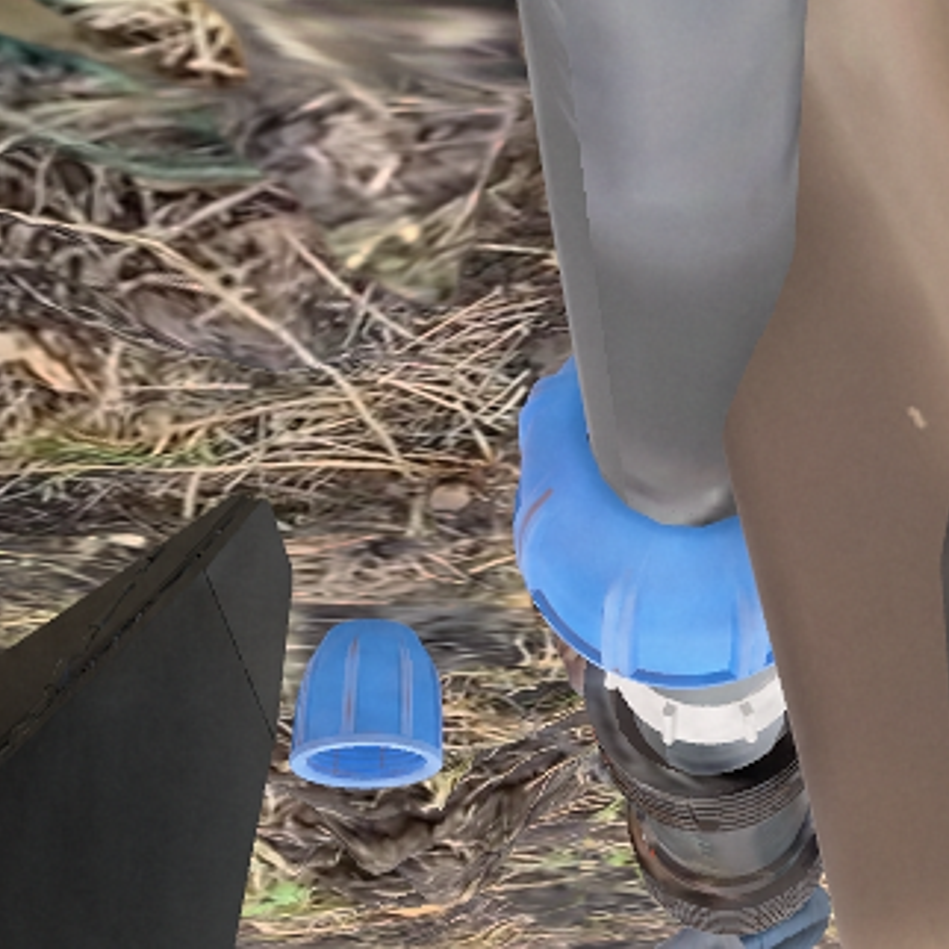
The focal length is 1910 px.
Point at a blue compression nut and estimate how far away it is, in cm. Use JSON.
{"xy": [363, 702], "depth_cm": 66.9}
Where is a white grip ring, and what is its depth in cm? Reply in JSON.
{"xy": [723, 723], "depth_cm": 31.5}
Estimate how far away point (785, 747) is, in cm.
33.4
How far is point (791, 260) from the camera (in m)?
0.22
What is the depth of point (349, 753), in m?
0.71
